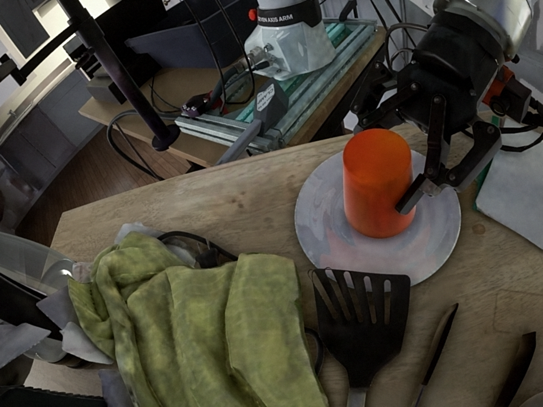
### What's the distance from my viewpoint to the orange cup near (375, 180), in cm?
The orange cup near (375, 180) sits about 19.6 centimetres away.

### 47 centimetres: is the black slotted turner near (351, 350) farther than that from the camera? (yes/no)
no

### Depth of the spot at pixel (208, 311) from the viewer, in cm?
I'd estimate 22.9 centimetres.

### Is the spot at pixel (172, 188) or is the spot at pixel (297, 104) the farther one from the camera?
The spot at pixel (297, 104).

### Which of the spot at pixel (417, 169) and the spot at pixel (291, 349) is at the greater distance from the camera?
That's the spot at pixel (417, 169).

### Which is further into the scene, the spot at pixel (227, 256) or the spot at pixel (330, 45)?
The spot at pixel (330, 45) is the farther one.

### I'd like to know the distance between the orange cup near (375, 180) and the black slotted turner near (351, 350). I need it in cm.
I get 14.2 centimetres.

